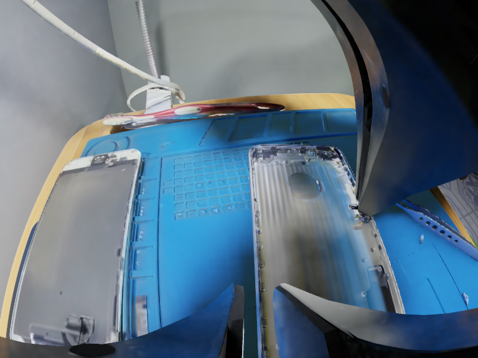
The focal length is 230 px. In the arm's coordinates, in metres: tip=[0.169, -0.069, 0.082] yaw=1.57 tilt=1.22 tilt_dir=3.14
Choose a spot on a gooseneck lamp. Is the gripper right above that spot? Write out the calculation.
Gooseneck lamp: at (142, 13)
Going straight down, the gripper lands at: (254, 301)
Offset right in the picture: about -0.101 m
Offset up in the picture: about 0.211 m
Picture right, in the arm's axes = (cos(yaw), sin(yaw)) = (cos(1.57), sin(1.57)) = (0.001, 1.000)
Picture up, in the arm's axes = (-sin(yaw), cos(yaw)) = (-1.000, 0.001)
Move = offset right * picture right + offset up * picture up = -0.101 * (0.001, 1.000) + 0.211 * (-1.000, 0.001) = (-0.211, -0.101) m
Goal = tip + move = (0.169, -0.069) + (-0.211, -0.101) = (-0.042, -0.170) m
Length of the move = sqrt((-0.211)^2 + (-0.101)^2) = 0.234 m
Lined up (within 0.02 m)? 0.234 >= 0.02, so no
